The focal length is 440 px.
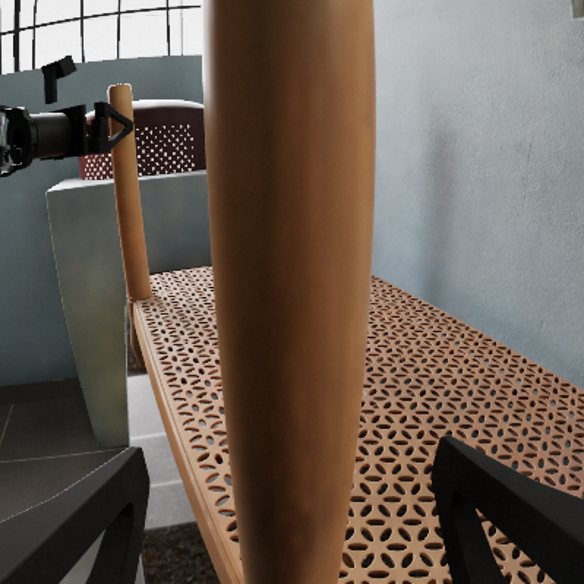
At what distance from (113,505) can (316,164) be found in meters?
0.080

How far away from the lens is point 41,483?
3.809 feet

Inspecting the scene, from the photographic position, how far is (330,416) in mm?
101

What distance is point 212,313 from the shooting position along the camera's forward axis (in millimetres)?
640

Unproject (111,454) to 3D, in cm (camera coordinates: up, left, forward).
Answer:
(-55.7, 61.3, 133.7)

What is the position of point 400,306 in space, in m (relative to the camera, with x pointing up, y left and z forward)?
(-0.022, -0.168, 0.663)

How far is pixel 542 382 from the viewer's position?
44.8 cm

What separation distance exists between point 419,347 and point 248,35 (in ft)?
1.681

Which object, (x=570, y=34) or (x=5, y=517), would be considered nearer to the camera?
(x=570, y=34)

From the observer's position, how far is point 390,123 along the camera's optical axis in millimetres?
870

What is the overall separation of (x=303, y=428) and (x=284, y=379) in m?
0.015

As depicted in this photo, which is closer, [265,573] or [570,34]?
[265,573]

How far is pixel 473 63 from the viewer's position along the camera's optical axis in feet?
1.987

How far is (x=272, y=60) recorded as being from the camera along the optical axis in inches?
2.76

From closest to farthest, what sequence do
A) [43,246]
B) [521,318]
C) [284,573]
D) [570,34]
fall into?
[284,573], [570,34], [521,318], [43,246]

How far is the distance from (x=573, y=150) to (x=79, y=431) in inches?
65.50

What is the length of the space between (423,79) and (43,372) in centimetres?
168.3

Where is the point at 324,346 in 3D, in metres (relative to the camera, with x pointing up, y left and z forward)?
(-0.012, -0.007, 0.093)

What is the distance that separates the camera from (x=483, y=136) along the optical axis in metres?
0.625

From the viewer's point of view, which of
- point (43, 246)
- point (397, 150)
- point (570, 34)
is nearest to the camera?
point (570, 34)

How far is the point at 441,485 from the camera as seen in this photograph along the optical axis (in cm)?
9.8

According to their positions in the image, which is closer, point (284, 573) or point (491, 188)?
point (284, 573)
